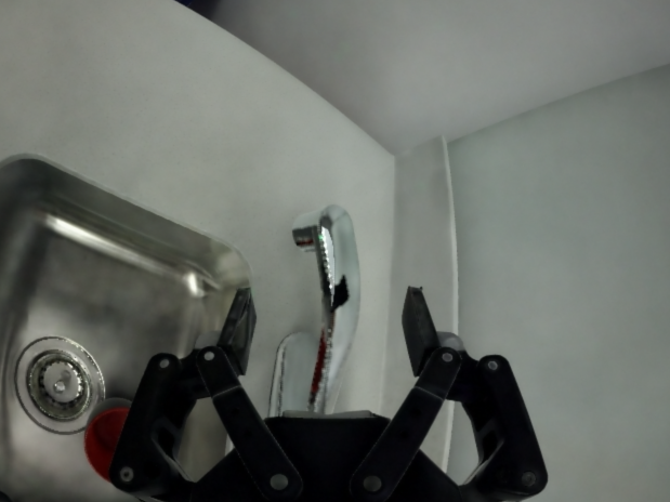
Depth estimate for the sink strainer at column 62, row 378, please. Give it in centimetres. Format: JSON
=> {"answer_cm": 24.7}
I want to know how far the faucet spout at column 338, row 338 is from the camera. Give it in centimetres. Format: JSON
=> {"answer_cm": 16.0}
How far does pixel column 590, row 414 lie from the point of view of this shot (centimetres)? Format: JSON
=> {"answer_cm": 19.5}
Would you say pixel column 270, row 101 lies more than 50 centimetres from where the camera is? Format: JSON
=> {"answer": false}
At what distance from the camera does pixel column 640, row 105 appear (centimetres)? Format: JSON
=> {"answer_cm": 22.4}
